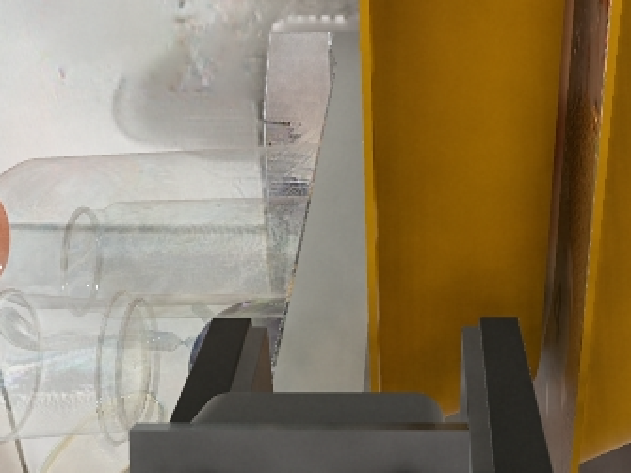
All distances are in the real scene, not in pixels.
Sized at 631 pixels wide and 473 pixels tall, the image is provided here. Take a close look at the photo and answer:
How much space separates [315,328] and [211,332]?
177 millimetres

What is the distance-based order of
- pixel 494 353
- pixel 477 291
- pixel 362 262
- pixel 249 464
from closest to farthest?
pixel 249 464 < pixel 494 353 < pixel 477 291 < pixel 362 262

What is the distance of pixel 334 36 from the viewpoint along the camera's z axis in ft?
1.979

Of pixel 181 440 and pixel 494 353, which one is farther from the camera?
pixel 494 353

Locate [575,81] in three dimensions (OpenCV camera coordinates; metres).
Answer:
(0.047, -0.028, 0.165)

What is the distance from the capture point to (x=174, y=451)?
0.077 m

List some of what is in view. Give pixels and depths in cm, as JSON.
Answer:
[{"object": "clear container", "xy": [51, 355], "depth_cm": 43.8}]

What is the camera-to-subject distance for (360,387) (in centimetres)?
30.5

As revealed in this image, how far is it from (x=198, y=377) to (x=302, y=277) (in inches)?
8.46

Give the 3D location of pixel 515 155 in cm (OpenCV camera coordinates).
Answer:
(3.6, -1.5, 16.6)

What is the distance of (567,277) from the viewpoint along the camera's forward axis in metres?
0.175

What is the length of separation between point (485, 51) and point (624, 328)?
2.35 inches

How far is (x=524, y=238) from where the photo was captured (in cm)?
17.5

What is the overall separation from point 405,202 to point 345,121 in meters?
0.326

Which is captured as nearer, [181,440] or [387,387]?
[181,440]

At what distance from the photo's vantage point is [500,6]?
0.152 meters

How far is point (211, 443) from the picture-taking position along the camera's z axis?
76 millimetres

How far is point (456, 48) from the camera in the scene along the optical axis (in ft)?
0.507
